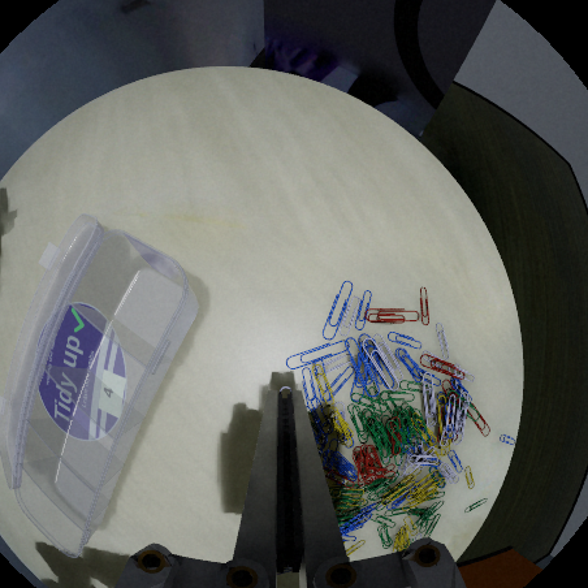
1. How far from the spot at pixel (294,414) is the clear organizer box at (91,407)?
[A] 9 centimetres
[B] 14 centimetres
[B]
2. Given the spot at pixel (250,534) and the spot at pixel (306,468), return the one closer to the camera.
[A] the spot at pixel (250,534)
[B] the spot at pixel (306,468)
[A]
3. Depth check: which is nearer the camera, the clear organizer box at (91,407) or the spot at pixel (396,437)?
[A] the clear organizer box at (91,407)
[B] the spot at pixel (396,437)
[A]
4. Let me know the depth of the spot at pixel (294,414).
[A] 18 centimetres
[B] 9 centimetres
[B]
5. Find the depth of the spot at pixel (394,507).
[A] 15 centimetres
[B] 9 centimetres
[A]
6. Depth of the spot at pixel (321,569) from the viewer? A rough figure will do.
3 centimetres
7. Judge whether the spot at pixel (429,394) lies more than 42 centimetres away from the camera.
[A] No
[B] Yes
[A]
8. In the actual world, the spot at pixel (394,507) is how far from the spot at pixel (306,468)?
[A] 35 centimetres
[B] 18 centimetres
[B]
